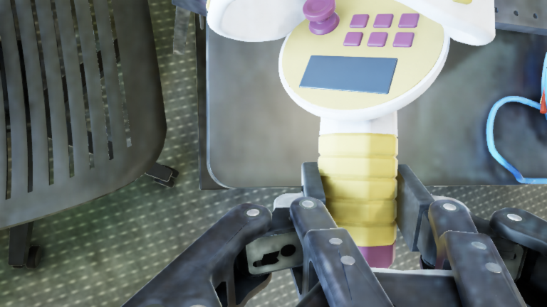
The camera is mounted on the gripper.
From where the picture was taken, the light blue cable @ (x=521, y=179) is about 13.9in away.
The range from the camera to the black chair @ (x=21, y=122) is 19.8in.
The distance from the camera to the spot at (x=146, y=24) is 22.0in.
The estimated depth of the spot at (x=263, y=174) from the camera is 11.8in.
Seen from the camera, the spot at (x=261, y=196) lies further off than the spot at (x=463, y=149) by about 24.9in.
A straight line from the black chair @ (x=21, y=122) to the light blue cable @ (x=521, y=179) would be 23.4in long.
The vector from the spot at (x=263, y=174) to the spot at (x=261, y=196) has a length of 27.5in.
